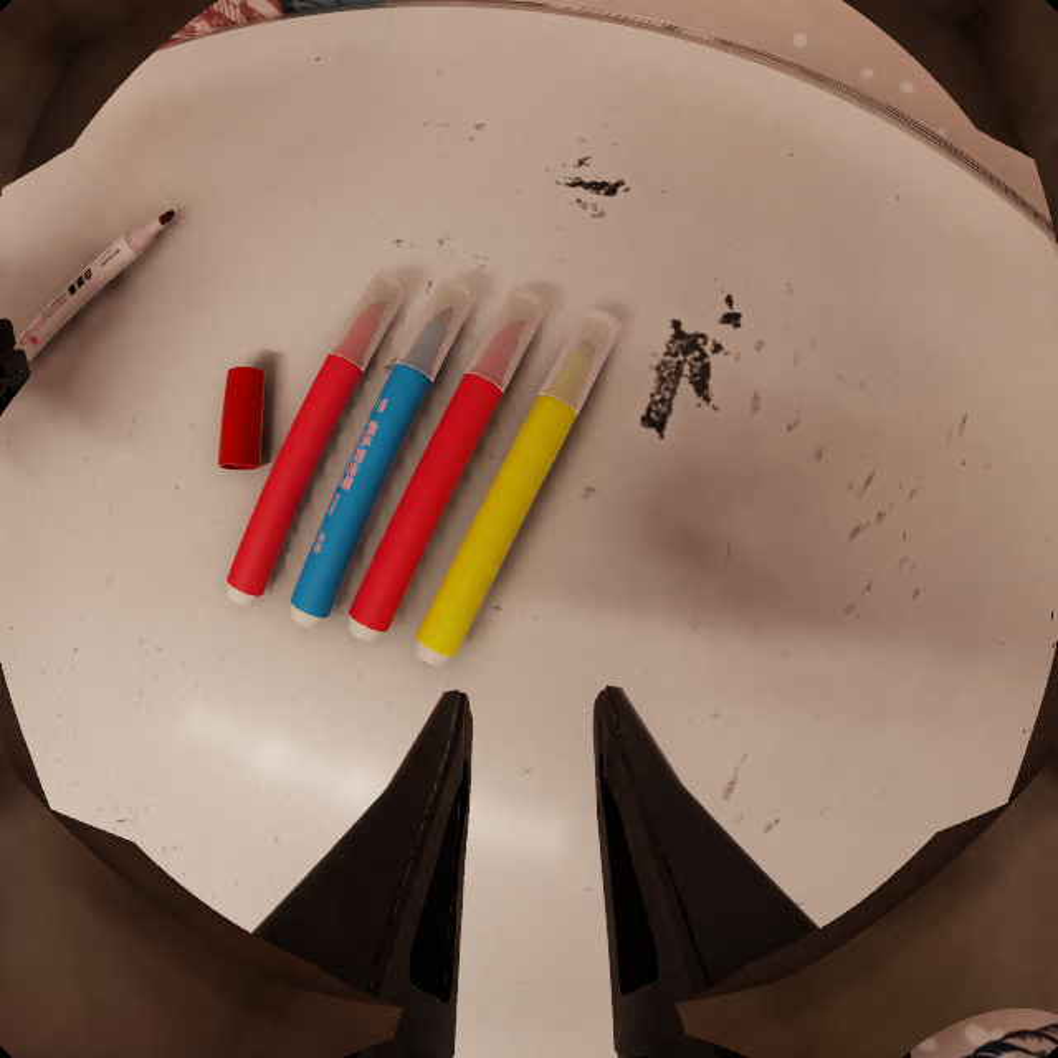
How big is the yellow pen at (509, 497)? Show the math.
Real size ≈ 9.7 cm
Edges: (426, 662), (559, 400)
Size in pixels = √((559 - 426)² + (662 - 400)²) = 294 px
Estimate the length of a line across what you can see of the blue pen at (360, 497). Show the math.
Real size ≈ 1.4 cm
Edges: (336, 487), (374, 504)
Size in pixels = √((374 - 336)² + (504 - 487)²) = 42 px
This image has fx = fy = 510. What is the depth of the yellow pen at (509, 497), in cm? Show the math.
Depth = focal length · real size / size in pixels = 510 · 9.7 / 294 = 16.8 cm
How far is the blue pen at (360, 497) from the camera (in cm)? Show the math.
Depth = focal length · real size / size in pixels = 510 · 1.4 / 42 = 17.0 cm
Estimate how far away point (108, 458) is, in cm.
18.2
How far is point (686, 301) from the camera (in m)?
0.178
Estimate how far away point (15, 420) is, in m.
0.184
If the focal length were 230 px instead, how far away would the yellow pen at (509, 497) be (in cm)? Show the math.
Depth = focal length · real size / size in pixels = 230 · 9.7 / 294 = 7.6 cm
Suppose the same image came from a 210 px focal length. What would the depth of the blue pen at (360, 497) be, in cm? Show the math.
Depth = focal length · real size / size in pixels = 210 · 1.4 / 42 = 7.0 cm
